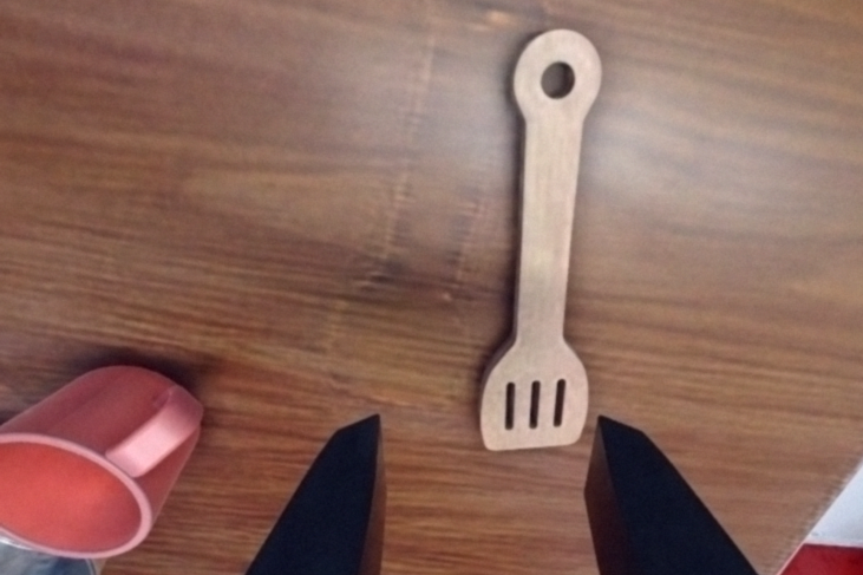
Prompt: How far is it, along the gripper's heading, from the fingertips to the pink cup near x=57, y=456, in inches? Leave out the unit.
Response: 1.7

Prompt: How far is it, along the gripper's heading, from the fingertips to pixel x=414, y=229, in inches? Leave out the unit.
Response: 2.5

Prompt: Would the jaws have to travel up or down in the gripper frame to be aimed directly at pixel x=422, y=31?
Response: up

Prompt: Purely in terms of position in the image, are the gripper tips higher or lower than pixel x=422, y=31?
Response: lower

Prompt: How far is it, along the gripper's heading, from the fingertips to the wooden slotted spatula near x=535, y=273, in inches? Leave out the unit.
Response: 2.2

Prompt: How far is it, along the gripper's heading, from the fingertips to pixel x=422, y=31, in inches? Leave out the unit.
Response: 2.6

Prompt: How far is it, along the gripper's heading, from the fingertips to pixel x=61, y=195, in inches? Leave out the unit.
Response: 2.5

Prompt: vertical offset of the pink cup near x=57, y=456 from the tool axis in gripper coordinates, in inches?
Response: down by 2.1

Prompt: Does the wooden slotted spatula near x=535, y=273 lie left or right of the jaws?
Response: right

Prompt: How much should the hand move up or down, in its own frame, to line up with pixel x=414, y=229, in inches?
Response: up by 1.2

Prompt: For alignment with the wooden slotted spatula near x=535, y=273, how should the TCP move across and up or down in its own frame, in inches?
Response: right by 0.8, then up by 0.7

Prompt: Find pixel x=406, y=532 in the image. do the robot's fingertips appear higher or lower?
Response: higher

